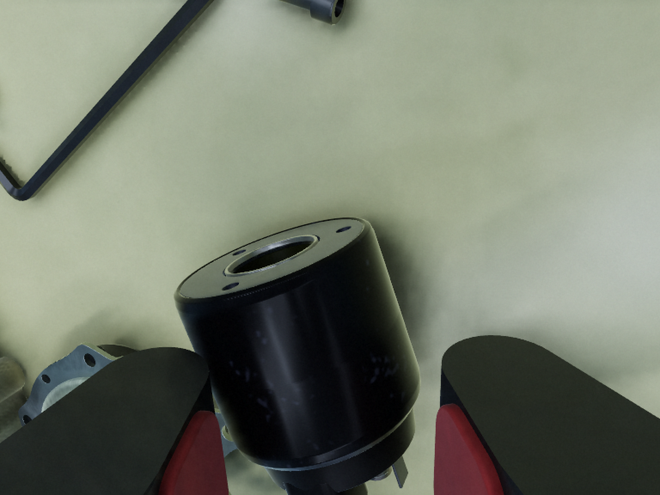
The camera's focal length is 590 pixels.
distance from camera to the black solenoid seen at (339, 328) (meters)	0.125
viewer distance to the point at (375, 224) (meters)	0.161
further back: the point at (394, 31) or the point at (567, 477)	point at (394, 31)
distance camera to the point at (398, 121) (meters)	0.149
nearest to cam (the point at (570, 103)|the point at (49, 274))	point at (570, 103)
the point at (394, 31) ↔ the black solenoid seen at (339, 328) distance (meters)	0.073
